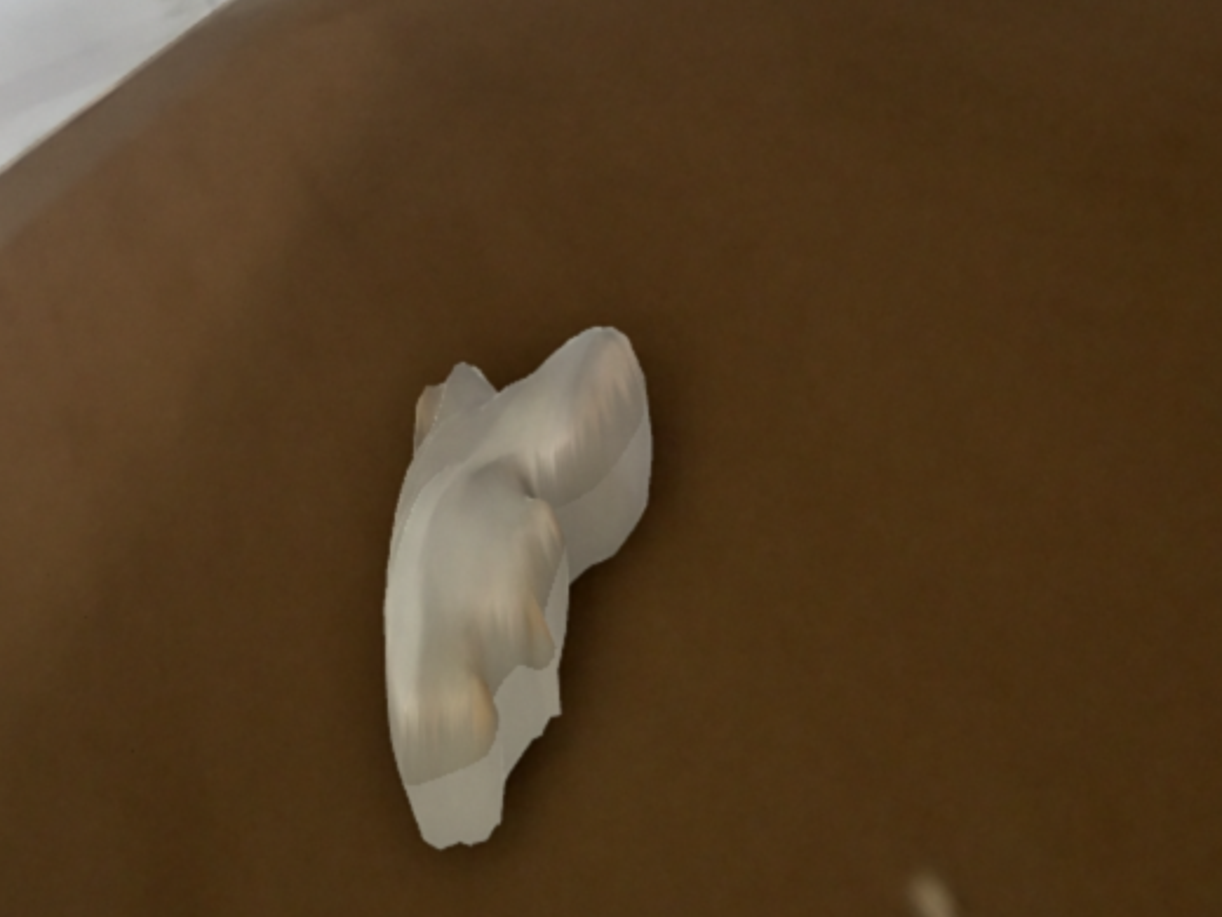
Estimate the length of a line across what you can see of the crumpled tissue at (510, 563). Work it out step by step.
True size ~ 4.8 cm
Opposite edges: (455, 843), (551, 355)
Apparent size = sqrt((551 - 455)**2 + (843 - 355)**2) = 497 px
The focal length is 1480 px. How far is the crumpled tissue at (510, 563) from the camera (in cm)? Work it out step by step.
Depth = focal length * true size / apparent size = 1480 * 4.8 / 497 = 14.3 cm
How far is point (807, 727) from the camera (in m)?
0.126
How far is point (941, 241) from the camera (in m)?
0.155
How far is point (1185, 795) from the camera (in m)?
0.108
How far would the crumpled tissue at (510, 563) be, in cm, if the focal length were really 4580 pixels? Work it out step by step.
Depth = focal length * true size / apparent size = 4580 * 4.8 / 497 = 44.2 cm
